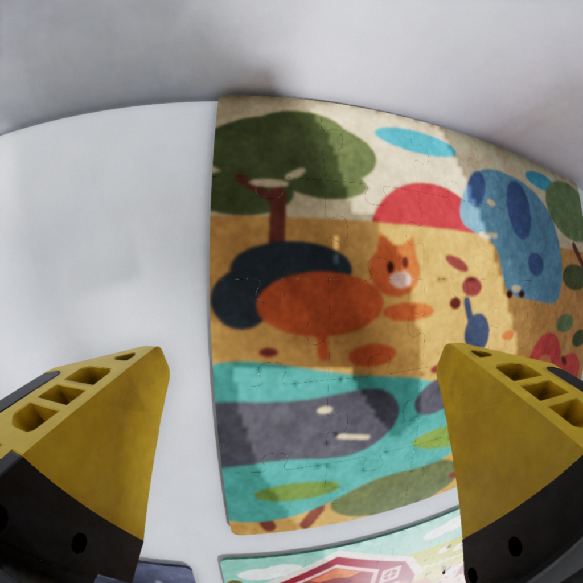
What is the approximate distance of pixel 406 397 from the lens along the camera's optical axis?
0.142 m

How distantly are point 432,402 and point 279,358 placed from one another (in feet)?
0.293

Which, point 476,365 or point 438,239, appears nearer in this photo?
point 476,365

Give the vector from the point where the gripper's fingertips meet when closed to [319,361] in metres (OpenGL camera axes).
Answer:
(0.009, -0.009, -0.039)

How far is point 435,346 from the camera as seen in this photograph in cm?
14.5

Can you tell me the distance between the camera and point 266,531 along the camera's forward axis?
0.128 m

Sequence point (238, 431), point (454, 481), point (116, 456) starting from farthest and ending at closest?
point (454, 481)
point (238, 431)
point (116, 456)

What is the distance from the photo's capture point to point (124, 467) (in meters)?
0.065

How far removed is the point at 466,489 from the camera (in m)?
0.067

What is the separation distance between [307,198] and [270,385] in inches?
3.35

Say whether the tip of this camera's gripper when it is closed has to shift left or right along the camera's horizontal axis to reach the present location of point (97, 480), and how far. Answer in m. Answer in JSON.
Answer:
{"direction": "left", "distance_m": 0.051}

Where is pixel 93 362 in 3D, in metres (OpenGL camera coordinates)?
(-0.058, -0.021, -0.074)

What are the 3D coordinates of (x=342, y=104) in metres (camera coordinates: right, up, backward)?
(0.027, 0.098, -0.135)

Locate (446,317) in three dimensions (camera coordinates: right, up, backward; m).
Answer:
(0.082, -0.014, -0.146)

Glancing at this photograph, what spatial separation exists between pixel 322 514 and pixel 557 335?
212 mm

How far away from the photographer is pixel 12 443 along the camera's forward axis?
0.113 ft

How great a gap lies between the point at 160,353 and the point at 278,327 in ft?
0.175

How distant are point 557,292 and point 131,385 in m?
0.268

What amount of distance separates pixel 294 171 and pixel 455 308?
0.110 meters

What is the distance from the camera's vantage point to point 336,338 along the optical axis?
0.134 metres

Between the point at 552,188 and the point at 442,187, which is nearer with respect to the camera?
the point at 442,187

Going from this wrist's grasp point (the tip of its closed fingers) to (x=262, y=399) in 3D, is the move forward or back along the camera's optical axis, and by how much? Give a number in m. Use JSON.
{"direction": "forward", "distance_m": 0.034}

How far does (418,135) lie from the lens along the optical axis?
5.65 inches

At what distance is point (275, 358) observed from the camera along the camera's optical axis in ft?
0.424

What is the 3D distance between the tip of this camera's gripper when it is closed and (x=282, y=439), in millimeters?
59

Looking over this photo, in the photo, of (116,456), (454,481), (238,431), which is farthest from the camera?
(454,481)

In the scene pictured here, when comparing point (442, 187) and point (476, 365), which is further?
point (442, 187)
